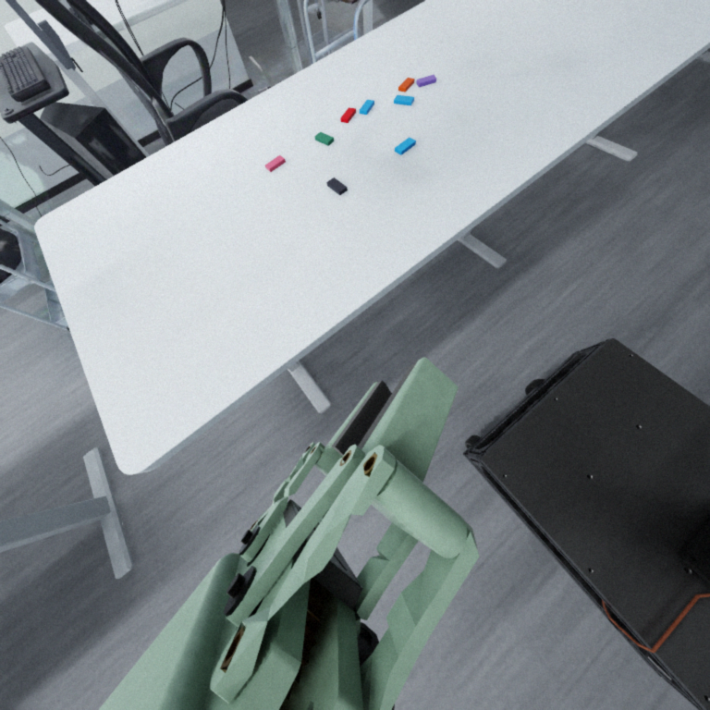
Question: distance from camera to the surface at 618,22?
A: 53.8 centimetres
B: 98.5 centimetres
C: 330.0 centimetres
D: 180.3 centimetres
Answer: A

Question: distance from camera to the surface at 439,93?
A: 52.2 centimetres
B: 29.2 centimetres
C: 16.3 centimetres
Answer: A

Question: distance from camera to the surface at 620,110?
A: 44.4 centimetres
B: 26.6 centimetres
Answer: A

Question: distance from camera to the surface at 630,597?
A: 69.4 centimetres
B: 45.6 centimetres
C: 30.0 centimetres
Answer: B

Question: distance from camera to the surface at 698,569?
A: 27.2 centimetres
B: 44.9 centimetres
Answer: B

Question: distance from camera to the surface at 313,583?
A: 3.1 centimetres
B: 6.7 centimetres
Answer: B

